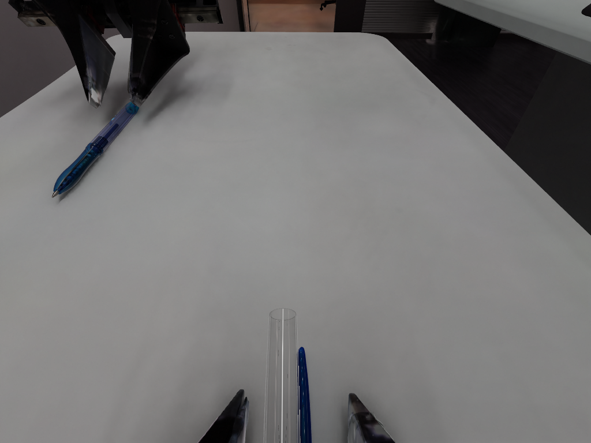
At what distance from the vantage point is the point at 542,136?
38.9 centimetres

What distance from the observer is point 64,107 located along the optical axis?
0.268m

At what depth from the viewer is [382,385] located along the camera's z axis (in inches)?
4.08

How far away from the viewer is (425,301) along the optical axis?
127mm

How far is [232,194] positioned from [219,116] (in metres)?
0.117

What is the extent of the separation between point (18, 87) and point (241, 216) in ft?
2.555

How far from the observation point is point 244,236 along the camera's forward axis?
15.4cm

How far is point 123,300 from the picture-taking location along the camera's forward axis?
0.126 metres

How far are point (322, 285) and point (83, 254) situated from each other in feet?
0.414

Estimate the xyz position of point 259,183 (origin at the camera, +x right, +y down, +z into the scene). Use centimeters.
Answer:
(-2.5, -2.6, 18.7)

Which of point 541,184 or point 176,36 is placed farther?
point 541,184

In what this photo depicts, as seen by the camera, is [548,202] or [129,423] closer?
[129,423]

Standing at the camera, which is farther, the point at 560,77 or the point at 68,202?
the point at 560,77

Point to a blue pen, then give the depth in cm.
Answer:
(126, 116), 23.8 cm

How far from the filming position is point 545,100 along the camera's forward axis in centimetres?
38.6

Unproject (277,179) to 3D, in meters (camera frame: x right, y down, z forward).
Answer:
(-0.012, -0.030, 0.191)

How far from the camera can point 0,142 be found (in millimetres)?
221

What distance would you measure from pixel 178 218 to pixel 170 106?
0.165 meters
